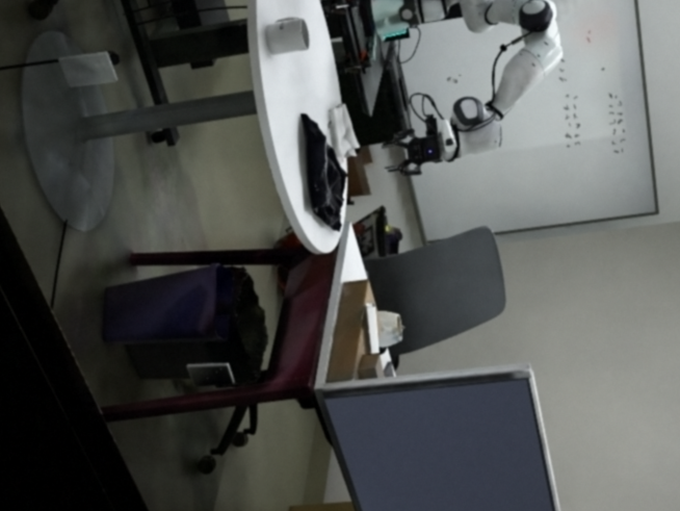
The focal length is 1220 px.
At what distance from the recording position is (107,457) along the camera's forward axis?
3492 mm

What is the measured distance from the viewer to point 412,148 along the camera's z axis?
3541 mm

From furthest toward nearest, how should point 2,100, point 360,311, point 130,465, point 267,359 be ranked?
1. point 267,359
2. point 130,465
3. point 360,311
4. point 2,100

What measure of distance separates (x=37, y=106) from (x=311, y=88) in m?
0.78

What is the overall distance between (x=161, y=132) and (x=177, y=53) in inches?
11.82

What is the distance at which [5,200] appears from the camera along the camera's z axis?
3219 mm

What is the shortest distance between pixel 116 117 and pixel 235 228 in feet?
5.20

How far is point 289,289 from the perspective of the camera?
365.2 centimetres

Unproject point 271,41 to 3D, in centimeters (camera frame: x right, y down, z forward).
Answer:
(-17.4, -54.6, 311.6)

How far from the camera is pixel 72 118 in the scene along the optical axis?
3593 millimetres

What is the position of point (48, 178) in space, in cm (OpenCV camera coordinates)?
(-82.6, -21.8, 344.9)

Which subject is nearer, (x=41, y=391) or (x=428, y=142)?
(x=41, y=391)

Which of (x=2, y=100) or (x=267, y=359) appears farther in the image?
(x=267, y=359)

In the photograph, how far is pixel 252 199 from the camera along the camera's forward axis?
5414 mm

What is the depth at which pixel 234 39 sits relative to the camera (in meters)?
4.11

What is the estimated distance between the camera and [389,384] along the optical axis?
321.7 cm

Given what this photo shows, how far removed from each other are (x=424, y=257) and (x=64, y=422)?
160.8 cm
